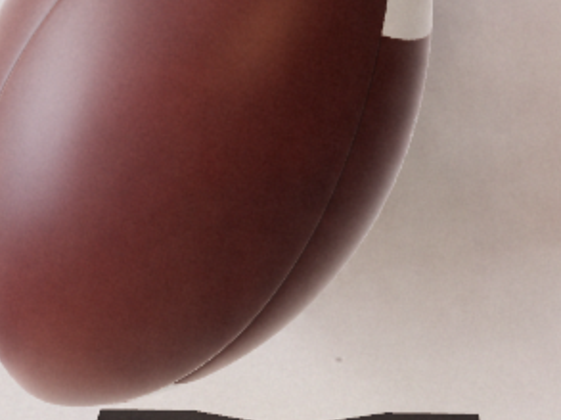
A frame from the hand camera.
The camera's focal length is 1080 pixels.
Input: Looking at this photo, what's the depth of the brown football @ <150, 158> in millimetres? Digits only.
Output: 310
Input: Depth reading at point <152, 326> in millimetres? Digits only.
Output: 342
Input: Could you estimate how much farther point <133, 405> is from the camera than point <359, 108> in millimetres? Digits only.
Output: 208
